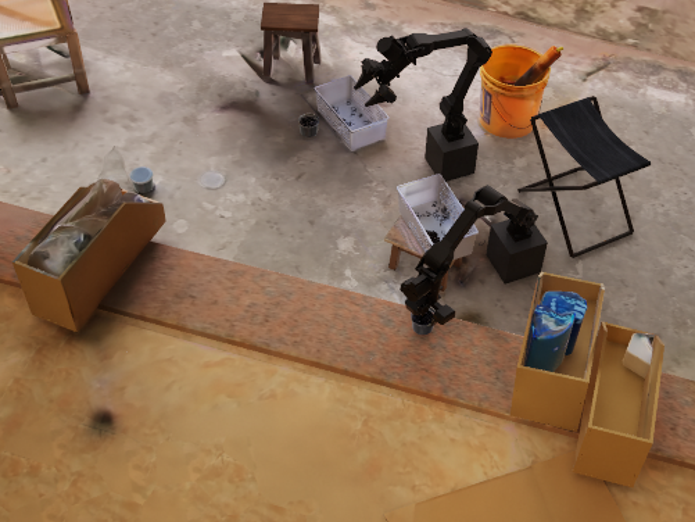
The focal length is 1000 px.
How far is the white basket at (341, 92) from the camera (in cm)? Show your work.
Real size: about 30.4 cm
Opposite edges: (327, 83), (376, 141)
Size in pixels = sqrt((376 - 327)^2 + (141 - 83)^2) = 76 px
Depth = focal length * real size / size in pixels = 1000 * 30.4 / 76 = 400.0 cm
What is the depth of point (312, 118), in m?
3.777
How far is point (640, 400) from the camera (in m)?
3.010
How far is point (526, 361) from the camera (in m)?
2.971
